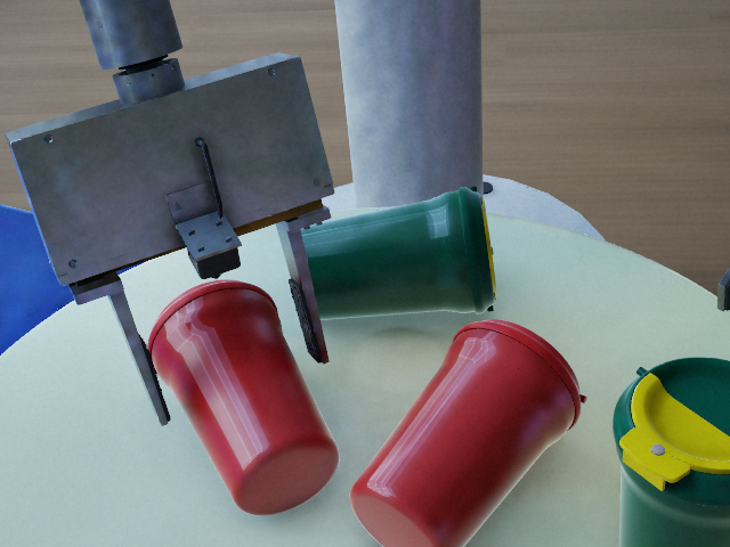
estimated depth of pixel (477, 196)	75 cm
depth of the red tumbler near (217, 361)	66 cm
pixel (83, 5) distance from viewpoint	59 cm
pixel (456, 32) behind pixel (268, 120) (depth)	54 cm
